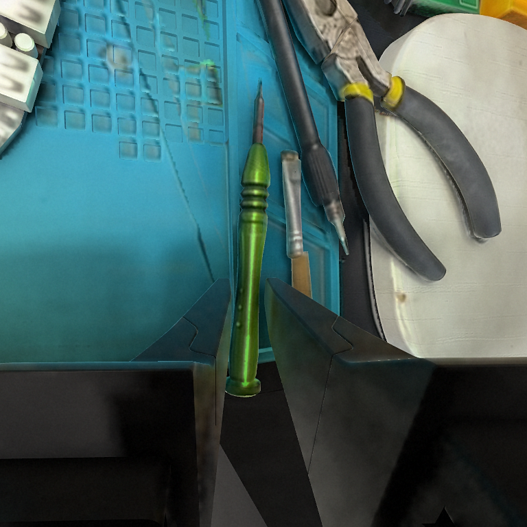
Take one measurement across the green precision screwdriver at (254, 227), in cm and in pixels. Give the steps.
Real span ≈ 10.5 cm
Endpoints: (242, 396), (264, 105)
Span in the image = √((264 − 242)² + (396 − 105)²) = 292 px
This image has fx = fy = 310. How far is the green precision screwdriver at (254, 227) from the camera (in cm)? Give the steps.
Distance = focal length × real span ÷ span in the image = 310 × 10.5 ÷ 292 = 11.1 cm
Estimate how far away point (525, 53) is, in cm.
15.2
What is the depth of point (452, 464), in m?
0.037
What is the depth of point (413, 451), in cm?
4.1
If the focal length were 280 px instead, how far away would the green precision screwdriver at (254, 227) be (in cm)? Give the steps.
Distance = focal length × real span ÷ span in the image = 280 × 10.5 ÷ 292 = 10.1 cm
